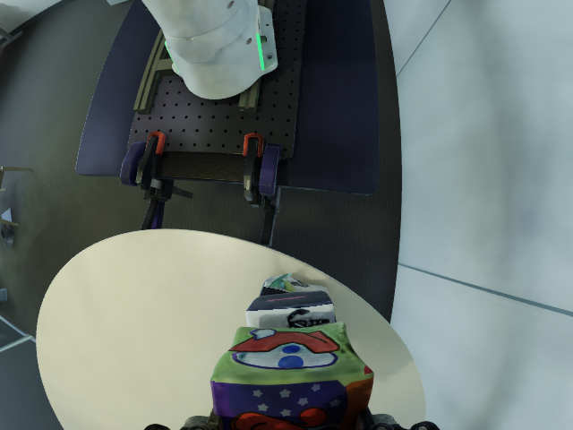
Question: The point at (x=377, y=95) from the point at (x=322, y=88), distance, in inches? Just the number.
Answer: 4.0

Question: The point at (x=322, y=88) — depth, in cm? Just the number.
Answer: 42.0

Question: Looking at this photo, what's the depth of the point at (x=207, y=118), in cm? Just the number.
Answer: 40.6

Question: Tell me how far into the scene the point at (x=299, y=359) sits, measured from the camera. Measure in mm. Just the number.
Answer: 121

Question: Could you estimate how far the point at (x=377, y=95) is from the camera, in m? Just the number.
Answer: 0.419

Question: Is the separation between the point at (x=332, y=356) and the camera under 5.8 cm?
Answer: No

